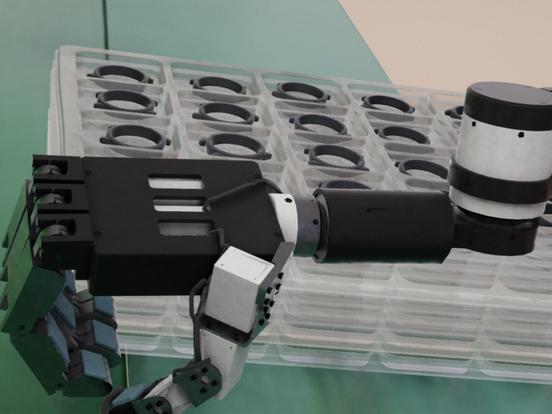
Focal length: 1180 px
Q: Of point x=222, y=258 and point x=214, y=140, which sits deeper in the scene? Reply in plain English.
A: Point x=214, y=140, it's more distant.
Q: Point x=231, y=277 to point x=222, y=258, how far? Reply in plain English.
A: ~14 mm
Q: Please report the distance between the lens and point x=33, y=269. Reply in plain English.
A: It's 700 mm away.
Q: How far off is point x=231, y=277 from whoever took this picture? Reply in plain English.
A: Depth: 689 mm.
